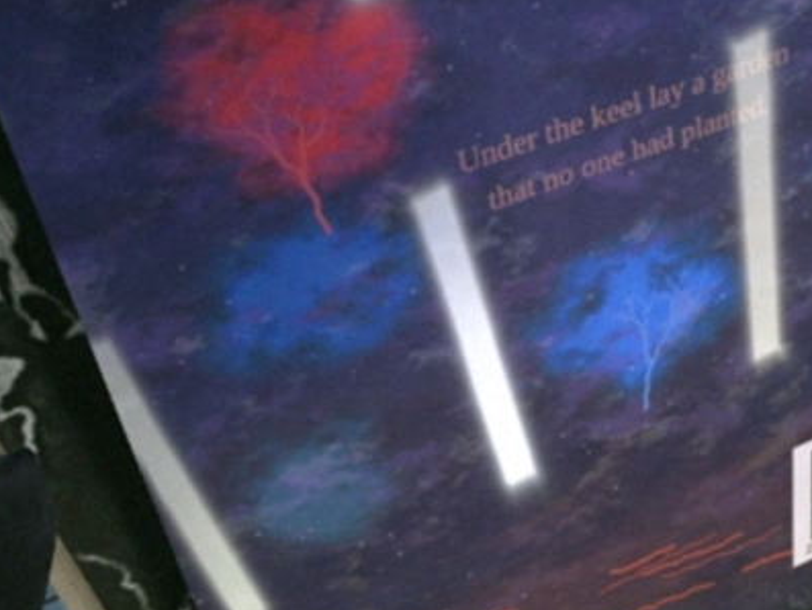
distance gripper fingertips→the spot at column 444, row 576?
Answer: About 3.4 inches
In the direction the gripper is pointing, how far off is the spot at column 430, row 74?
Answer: About 2.2 inches
